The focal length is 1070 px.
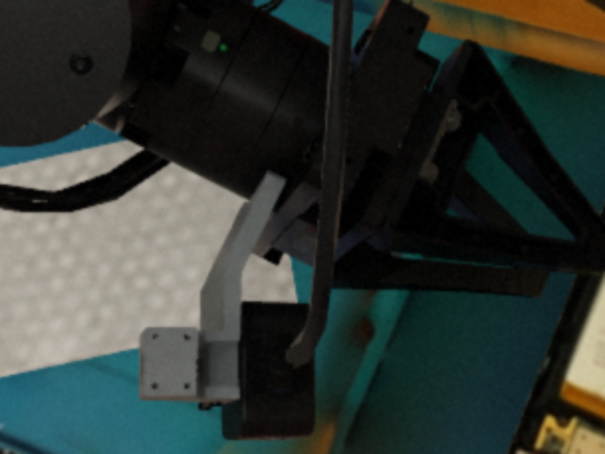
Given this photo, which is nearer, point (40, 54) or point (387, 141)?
point (40, 54)

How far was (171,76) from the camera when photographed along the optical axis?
1.088 ft

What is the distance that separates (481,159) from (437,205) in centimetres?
11.0

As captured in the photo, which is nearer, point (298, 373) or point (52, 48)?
point (52, 48)

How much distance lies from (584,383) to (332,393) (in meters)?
0.09

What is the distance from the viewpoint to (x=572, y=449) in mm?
345

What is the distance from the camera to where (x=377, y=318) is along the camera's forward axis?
0.40 m

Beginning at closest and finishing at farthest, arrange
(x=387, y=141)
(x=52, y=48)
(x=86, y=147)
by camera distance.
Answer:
(x=52, y=48)
(x=387, y=141)
(x=86, y=147)

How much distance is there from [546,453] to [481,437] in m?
0.03

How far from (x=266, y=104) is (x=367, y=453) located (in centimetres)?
13.2

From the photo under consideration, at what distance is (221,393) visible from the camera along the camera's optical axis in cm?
30.8

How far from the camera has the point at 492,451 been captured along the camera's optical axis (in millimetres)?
368

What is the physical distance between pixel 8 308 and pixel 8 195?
4.03 inches

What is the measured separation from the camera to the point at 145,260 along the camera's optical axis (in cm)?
42.2

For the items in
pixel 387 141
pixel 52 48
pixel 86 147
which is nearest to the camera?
pixel 52 48

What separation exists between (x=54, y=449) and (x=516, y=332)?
0.18m

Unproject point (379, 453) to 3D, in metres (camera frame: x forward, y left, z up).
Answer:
(0.375, -0.027, -0.080)

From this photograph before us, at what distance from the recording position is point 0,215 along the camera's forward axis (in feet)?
1.46

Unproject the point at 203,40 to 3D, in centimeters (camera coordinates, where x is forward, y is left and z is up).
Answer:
(32.2, 3.0, 5.6)

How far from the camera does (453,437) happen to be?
0.37 metres

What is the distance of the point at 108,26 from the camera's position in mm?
250

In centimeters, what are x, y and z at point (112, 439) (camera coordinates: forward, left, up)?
(39.7, 7.1, -7.9)
